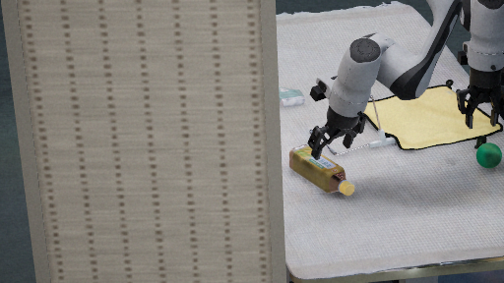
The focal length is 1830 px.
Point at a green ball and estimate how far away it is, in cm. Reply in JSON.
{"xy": [492, 152], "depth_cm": 436.7}
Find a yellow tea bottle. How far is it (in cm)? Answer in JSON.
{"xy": [322, 174], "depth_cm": 428.1}
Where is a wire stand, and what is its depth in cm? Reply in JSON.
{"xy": [382, 137], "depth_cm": 449.1}
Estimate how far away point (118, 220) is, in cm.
366.1
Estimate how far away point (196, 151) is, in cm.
359.0
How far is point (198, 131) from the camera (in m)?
3.568
